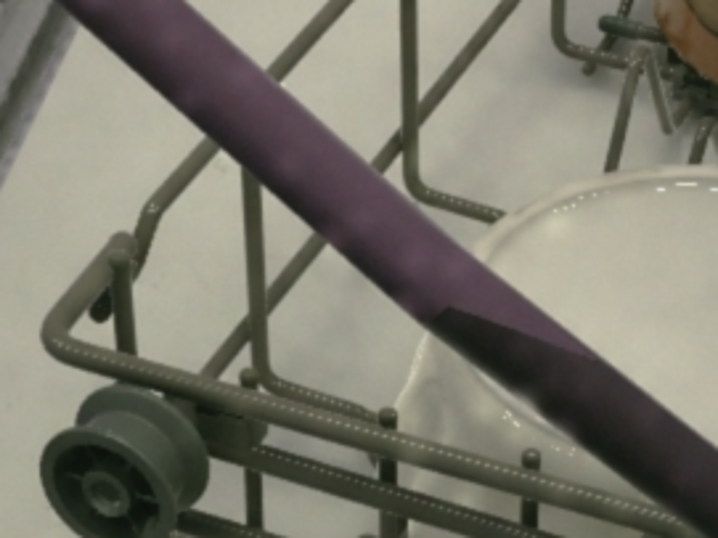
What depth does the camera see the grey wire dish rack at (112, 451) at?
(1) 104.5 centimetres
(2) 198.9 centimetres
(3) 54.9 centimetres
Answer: (3)
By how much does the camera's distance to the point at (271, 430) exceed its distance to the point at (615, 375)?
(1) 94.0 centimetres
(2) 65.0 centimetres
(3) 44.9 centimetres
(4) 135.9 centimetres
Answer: (3)
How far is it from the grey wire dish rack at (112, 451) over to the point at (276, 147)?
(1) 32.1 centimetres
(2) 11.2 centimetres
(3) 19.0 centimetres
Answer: (1)
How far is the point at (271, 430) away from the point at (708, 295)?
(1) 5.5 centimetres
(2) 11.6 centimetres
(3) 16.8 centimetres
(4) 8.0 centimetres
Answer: (2)
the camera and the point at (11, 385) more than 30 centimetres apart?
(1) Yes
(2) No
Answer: (1)
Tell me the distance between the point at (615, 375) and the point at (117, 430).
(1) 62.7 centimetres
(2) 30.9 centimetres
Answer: (2)
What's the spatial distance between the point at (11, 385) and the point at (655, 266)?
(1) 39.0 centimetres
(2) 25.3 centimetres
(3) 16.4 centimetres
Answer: (3)
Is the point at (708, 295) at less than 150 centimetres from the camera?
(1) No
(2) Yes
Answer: (2)
